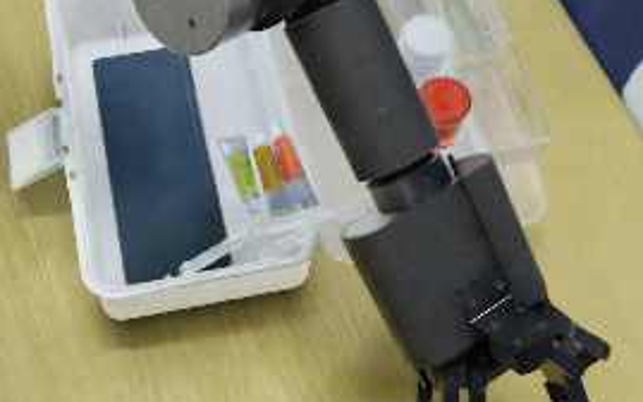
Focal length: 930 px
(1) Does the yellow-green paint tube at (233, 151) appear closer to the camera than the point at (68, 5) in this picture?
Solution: Yep.
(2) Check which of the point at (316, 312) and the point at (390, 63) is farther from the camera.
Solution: The point at (316, 312).
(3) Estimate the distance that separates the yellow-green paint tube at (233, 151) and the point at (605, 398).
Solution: Approx. 11.8in.
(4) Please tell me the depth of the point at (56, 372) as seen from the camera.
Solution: Approx. 24.3in.
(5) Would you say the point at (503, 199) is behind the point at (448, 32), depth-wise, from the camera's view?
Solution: Nope.
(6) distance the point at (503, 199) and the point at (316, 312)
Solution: Approx. 8.0in.
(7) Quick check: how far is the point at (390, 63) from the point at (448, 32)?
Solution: Approx. 6.0in.
